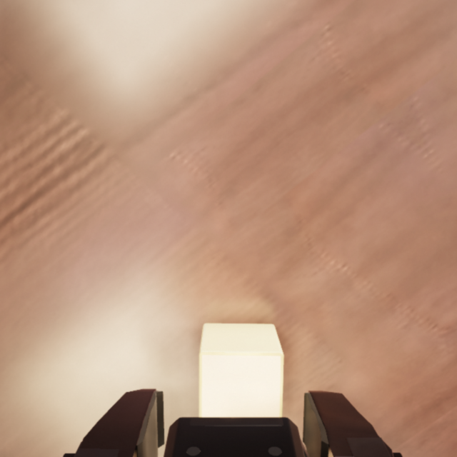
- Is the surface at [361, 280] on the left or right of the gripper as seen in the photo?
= right
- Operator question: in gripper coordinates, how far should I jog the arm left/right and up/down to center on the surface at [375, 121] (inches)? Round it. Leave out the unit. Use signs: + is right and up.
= 2, 4
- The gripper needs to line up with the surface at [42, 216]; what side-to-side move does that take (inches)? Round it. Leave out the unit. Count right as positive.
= -3
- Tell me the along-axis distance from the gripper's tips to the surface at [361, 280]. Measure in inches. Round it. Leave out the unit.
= 1
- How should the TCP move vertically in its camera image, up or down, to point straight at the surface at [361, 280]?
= up
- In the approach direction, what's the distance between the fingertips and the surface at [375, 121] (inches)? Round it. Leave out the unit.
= 1
